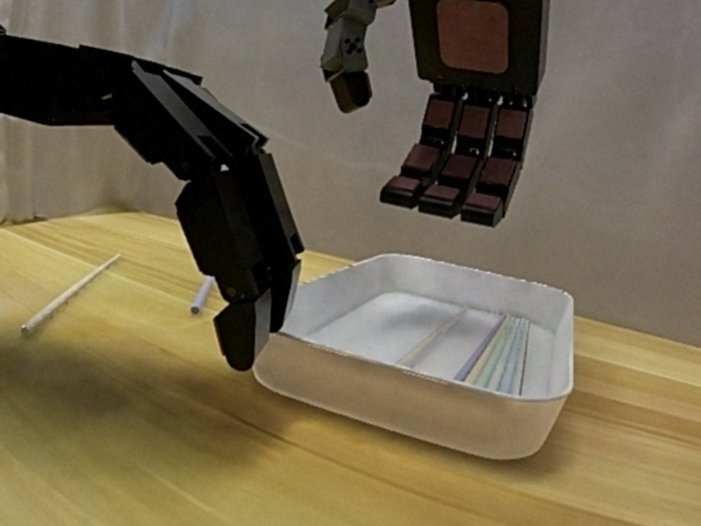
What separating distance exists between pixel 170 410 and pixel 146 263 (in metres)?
0.324

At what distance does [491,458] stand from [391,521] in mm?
75

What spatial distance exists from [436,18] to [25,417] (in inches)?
15.25

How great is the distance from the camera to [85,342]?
0.312 metres

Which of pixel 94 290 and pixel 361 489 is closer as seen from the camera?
pixel 361 489

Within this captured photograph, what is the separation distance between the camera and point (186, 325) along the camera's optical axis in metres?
0.367

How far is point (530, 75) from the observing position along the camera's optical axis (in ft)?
1.180

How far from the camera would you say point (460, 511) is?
18.8 cm

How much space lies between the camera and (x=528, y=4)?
311mm

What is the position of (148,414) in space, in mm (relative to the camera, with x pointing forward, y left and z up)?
(239, 109, -76)

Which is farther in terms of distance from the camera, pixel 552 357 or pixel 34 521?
pixel 552 357

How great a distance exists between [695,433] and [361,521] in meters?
0.243

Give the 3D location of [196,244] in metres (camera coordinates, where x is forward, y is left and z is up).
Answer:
(0.207, 0.067, 0.009)

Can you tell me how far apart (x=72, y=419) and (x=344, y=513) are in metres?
0.150

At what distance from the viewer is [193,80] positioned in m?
0.279

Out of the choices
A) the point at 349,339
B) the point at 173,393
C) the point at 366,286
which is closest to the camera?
the point at 173,393

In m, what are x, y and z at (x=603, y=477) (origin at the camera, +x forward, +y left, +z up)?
(0.213, -0.129, -0.111)

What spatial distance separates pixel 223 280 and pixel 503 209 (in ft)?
0.817

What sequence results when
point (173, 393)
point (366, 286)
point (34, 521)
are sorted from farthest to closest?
1. point (366, 286)
2. point (173, 393)
3. point (34, 521)

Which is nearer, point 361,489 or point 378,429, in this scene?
point 361,489

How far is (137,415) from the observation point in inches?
9.27

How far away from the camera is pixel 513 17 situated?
1.069 ft

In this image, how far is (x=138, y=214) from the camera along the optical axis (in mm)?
852
